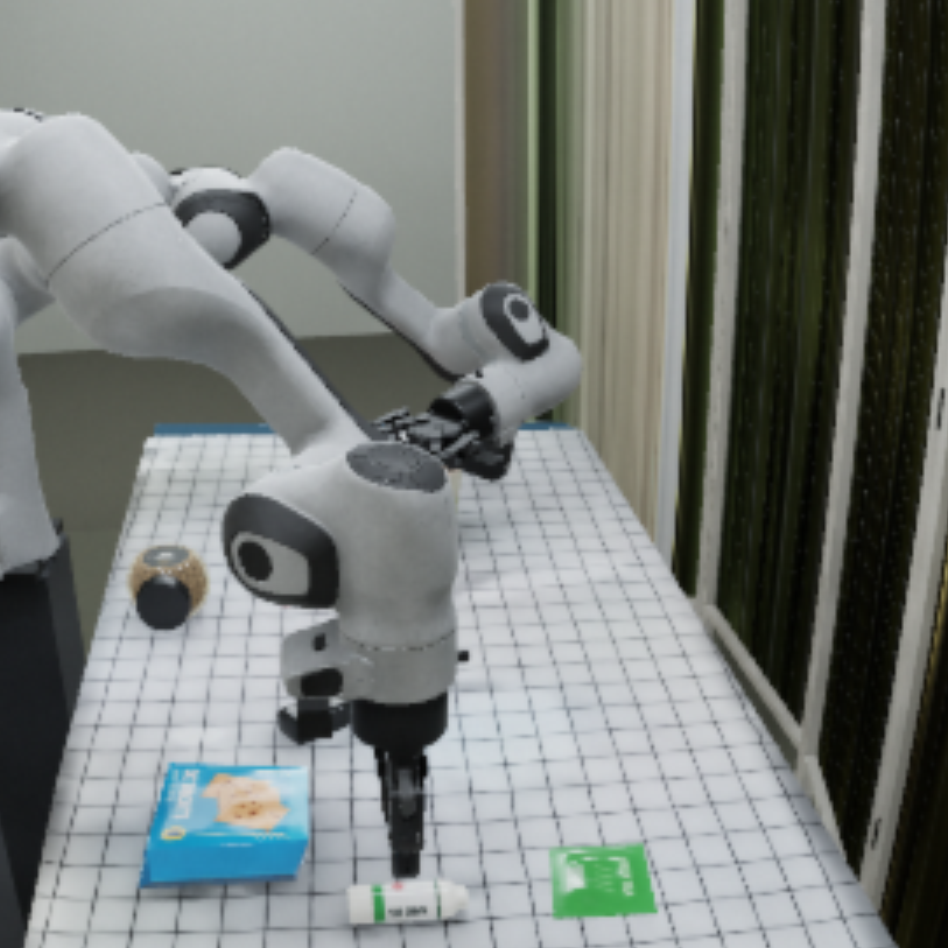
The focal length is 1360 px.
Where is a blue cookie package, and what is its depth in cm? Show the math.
Location: (243, 837)
Edge pixels: (153, 825), (306, 825)
Apparent size = 306 - 153 = 153 px
True size: about 13.7 cm
Distance from the camera = focal length * true size / apparent size = 1360 * 13.7 / 153 = 121.8 cm
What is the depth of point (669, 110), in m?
2.600
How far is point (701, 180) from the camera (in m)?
2.638
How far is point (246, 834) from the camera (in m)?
1.145
